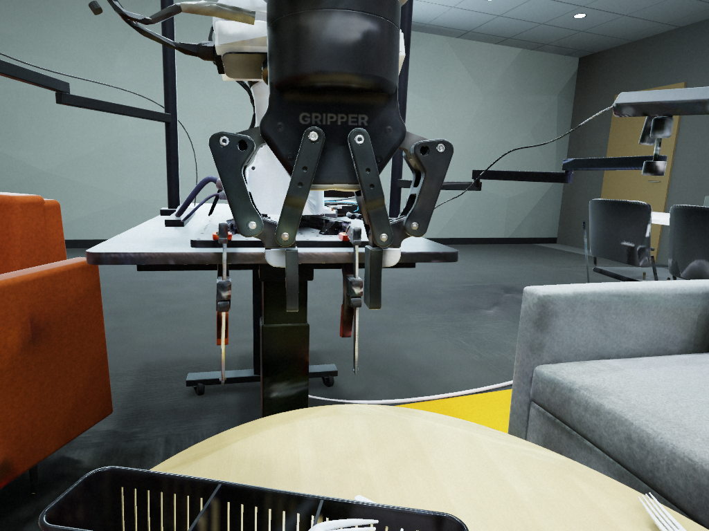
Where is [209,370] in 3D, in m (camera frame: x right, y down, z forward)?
(-0.654, 0.473, 2.047)

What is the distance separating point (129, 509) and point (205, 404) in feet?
4.964

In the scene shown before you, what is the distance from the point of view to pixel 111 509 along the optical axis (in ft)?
1.075

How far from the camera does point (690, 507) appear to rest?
76.5cm

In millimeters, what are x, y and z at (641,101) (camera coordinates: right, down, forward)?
(472, -270, 746)

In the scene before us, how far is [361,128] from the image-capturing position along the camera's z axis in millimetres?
256

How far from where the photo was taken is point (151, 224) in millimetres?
1031

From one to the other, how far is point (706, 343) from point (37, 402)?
1.786m

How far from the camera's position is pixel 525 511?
1.492 ft

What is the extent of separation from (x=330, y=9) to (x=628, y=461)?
99.5 centimetres

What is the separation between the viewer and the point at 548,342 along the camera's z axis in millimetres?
1162

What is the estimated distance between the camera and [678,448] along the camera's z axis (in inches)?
31.63

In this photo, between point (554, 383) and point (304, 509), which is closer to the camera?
point (304, 509)

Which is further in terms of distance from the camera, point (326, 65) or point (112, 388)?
point (112, 388)

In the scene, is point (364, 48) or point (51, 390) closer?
point (364, 48)

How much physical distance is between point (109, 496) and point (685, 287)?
1445 millimetres

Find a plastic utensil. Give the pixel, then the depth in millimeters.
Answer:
[662, 527], 430 millimeters

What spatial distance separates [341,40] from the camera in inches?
8.80
